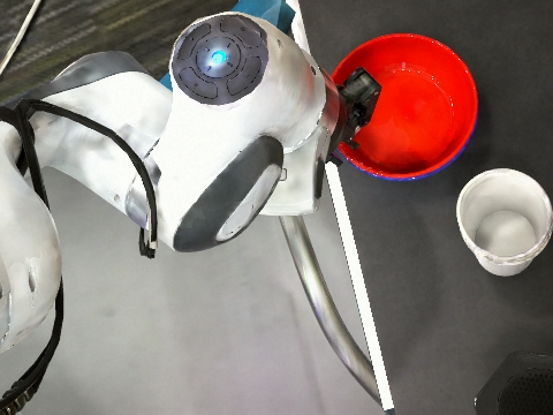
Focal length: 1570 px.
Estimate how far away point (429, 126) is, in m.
1.47
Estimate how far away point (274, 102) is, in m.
1.11
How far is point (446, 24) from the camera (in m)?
1.51
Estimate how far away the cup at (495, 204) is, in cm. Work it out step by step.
Real size ≈ 8.1 cm
Endpoints: (470, 179), (537, 247)
Size in the image = √((537 − 470)² + (247 − 179)²) = 95 px
Distance = focal length × real size / size in the image = 1570 × 8.1 / 95 = 133.9 cm
